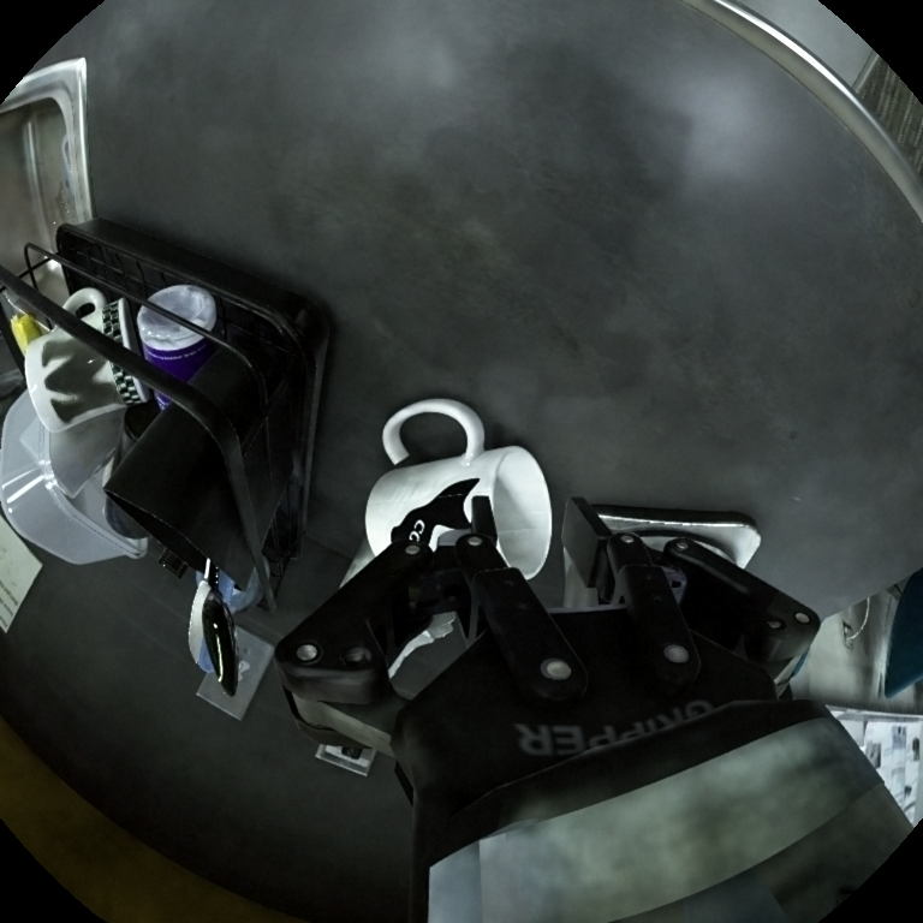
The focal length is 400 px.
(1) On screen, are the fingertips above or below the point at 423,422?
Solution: below
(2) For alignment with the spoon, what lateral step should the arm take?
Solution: left: 19.4 cm
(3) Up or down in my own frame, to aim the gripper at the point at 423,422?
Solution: up
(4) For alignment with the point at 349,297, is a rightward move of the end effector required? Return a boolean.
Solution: false
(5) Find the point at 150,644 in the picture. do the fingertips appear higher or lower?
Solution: higher
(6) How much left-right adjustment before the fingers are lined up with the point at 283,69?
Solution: left: 11.7 cm
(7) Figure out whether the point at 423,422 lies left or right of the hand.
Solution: left
